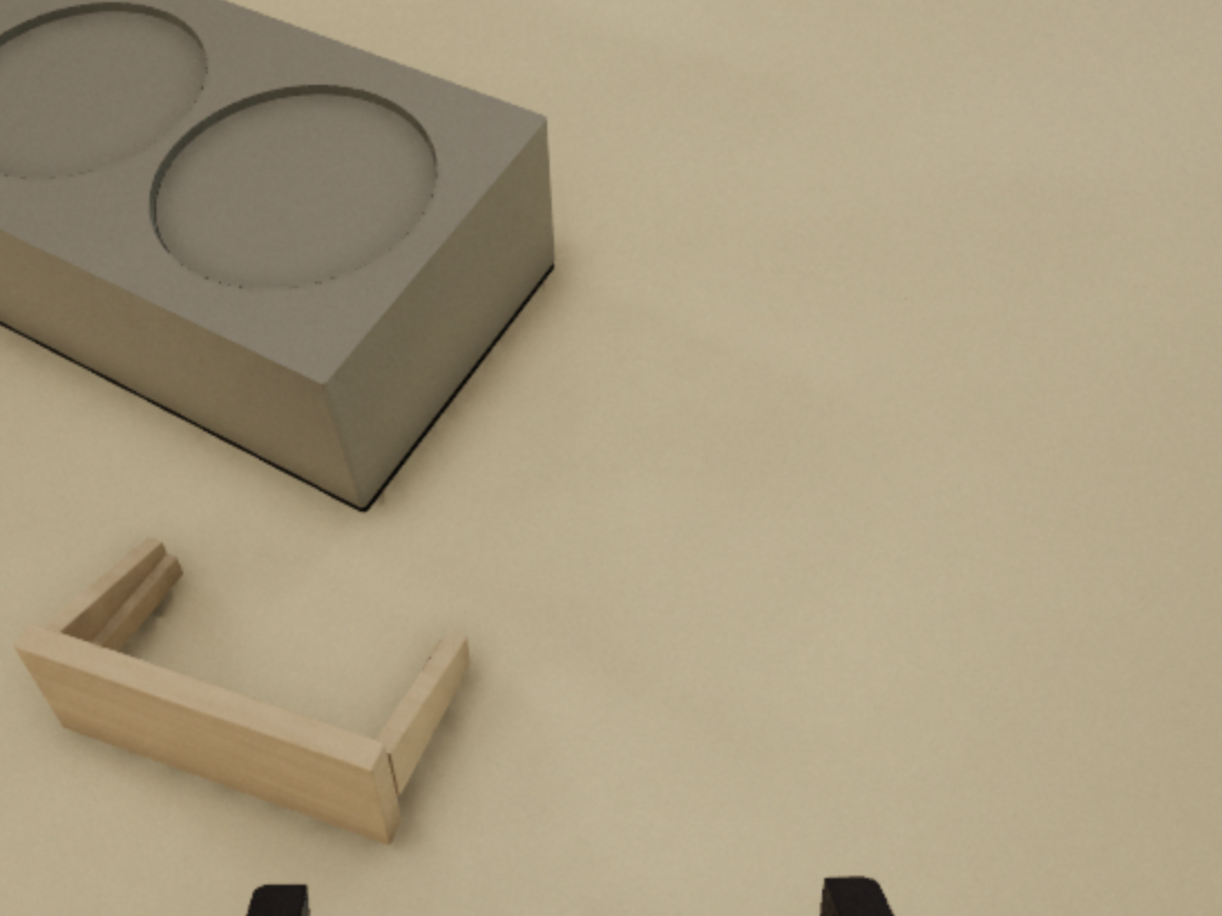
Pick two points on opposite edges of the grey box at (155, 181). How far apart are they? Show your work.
True size ≈ 13.5 cm
Opposite edges: (64, 357), (245, 9)
Size in pixels = √((245 − 64)² + (357 − 9)²) = 392 px
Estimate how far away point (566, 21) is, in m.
0.518
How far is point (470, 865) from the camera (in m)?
0.326
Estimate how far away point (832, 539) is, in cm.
37.1
